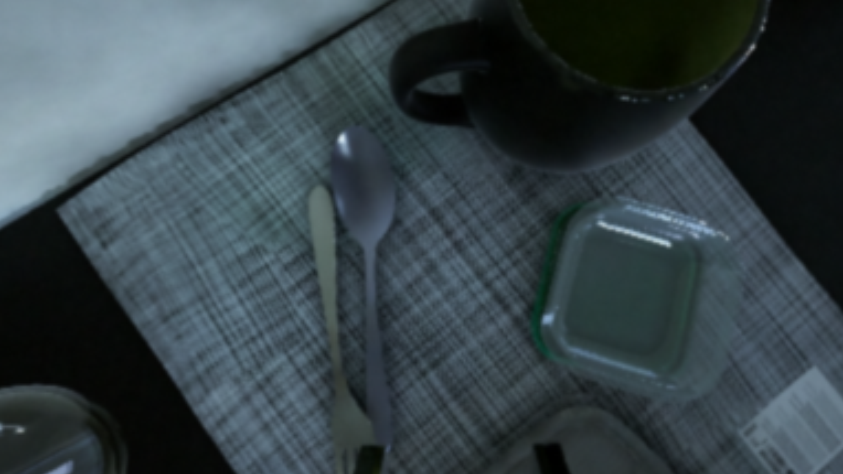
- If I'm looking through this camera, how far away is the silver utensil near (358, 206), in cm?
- ~21.9 centimeters
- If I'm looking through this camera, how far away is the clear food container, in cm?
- ~21.6 centimeters
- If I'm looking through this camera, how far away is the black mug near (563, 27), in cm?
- ~21.7 centimeters
